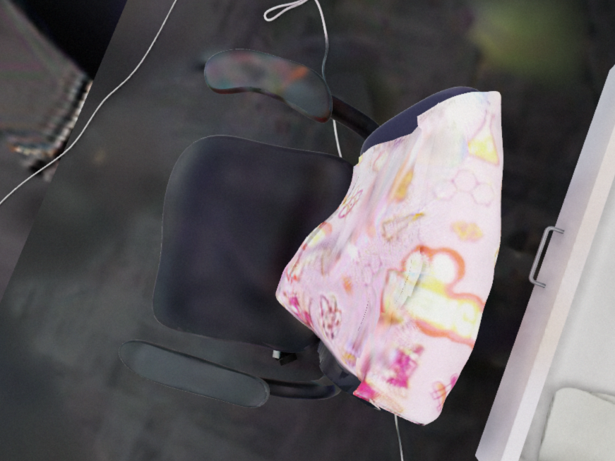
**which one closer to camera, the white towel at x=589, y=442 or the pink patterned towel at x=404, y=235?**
pink patterned towel

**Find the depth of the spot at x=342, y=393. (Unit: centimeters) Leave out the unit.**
158.0

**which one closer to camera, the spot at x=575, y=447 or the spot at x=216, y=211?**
spot at x=575, y=447

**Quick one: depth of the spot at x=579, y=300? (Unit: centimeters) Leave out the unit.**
86.7

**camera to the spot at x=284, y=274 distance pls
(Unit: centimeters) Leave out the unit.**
97.3

